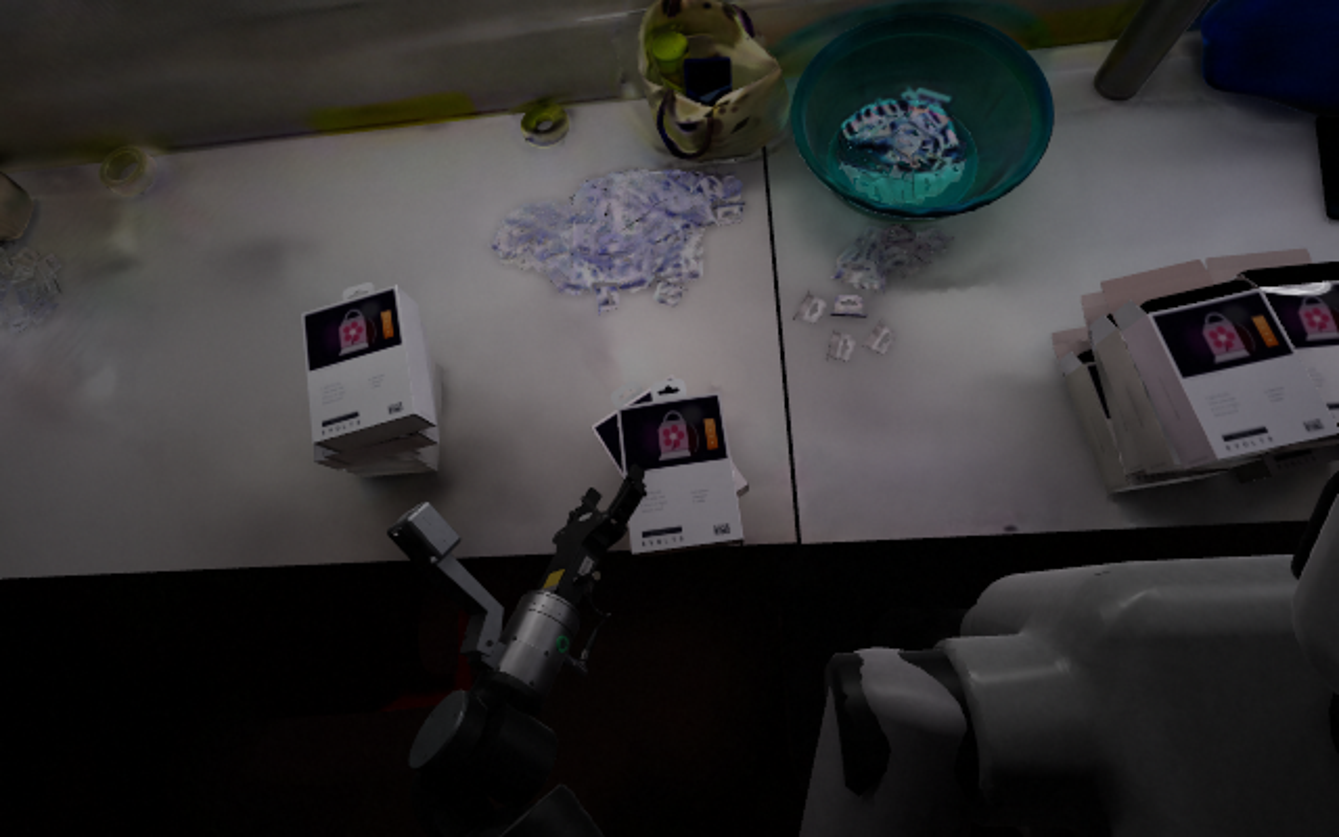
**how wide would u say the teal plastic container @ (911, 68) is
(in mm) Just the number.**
345

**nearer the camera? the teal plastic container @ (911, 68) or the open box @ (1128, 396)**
open box

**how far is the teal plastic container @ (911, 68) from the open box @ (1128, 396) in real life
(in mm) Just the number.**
591

